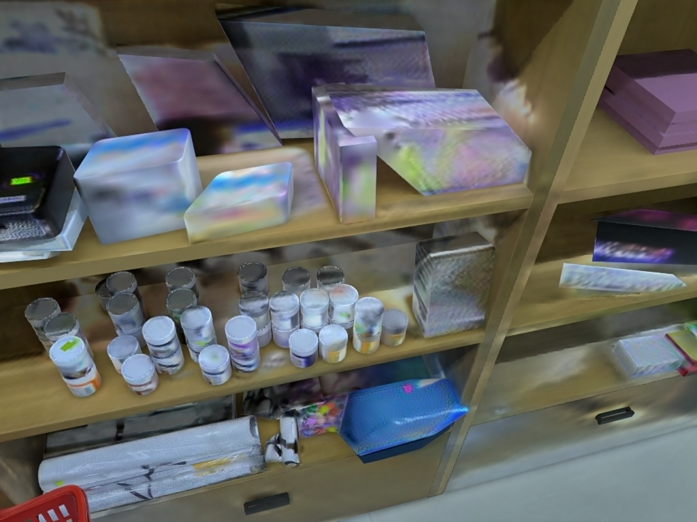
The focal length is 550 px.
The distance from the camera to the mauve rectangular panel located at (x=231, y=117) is eighty-four centimetres.
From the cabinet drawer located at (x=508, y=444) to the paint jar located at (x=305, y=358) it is eighty-two centimetres.
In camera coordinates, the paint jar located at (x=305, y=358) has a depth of ninety-nine centimetres.
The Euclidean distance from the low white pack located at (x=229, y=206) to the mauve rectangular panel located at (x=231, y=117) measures twenty centimetres.
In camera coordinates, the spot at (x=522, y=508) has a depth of one hundred sixty-three centimetres.
